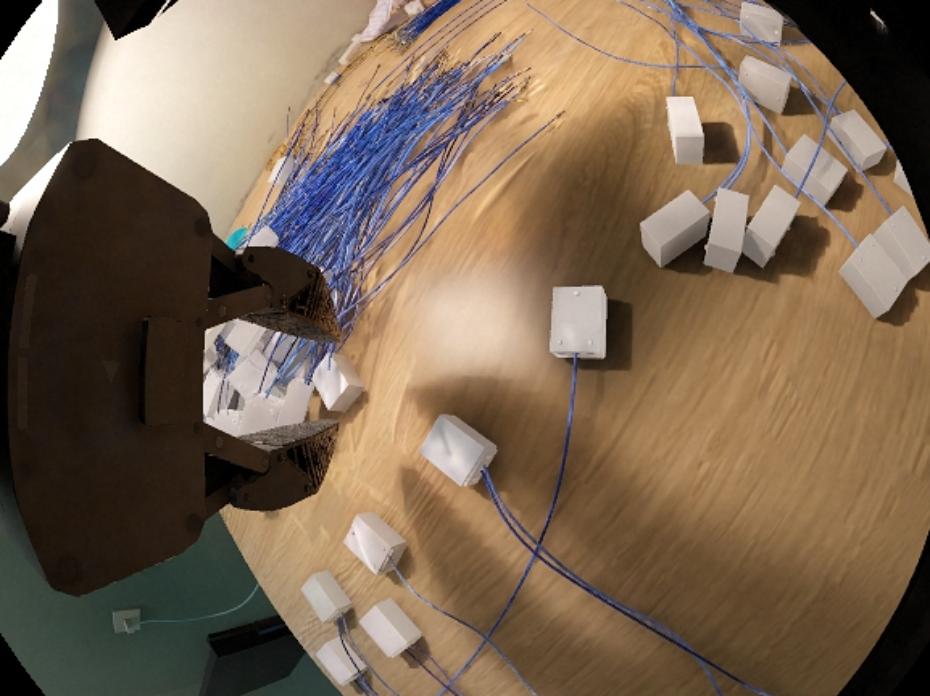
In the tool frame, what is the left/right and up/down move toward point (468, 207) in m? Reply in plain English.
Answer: Approximately 0.072 m to the right and 0.115 m up.
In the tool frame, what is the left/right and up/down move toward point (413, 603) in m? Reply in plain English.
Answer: Approximately 0.039 m to the right and 0.142 m down.
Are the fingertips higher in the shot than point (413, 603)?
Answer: Yes.
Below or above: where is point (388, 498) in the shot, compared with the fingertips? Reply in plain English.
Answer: In the shot, point (388, 498) is below the fingertips.
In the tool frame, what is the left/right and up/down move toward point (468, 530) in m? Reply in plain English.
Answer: Approximately 0.074 m to the right and 0.084 m down.
